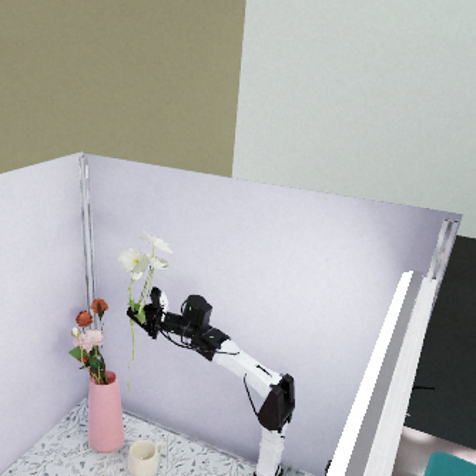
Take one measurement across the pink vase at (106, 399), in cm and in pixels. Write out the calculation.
Real span ≈ 28.0 cm
Endpoints: (106, 370), (106, 452)
Apparent span = 452 - 370 = 82 px
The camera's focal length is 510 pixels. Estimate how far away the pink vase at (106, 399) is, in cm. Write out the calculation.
Distance from the camera = focal length * real span / apparent span = 510 * 28.0 / 82 = 174.1 cm
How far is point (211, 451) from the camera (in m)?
1.756
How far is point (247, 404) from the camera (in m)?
1.689
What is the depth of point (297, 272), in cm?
140.2
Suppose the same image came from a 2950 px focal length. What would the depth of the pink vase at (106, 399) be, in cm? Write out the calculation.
Distance from the camera = focal length * real span / apparent span = 2950 * 28.0 / 82 = 1007.3 cm
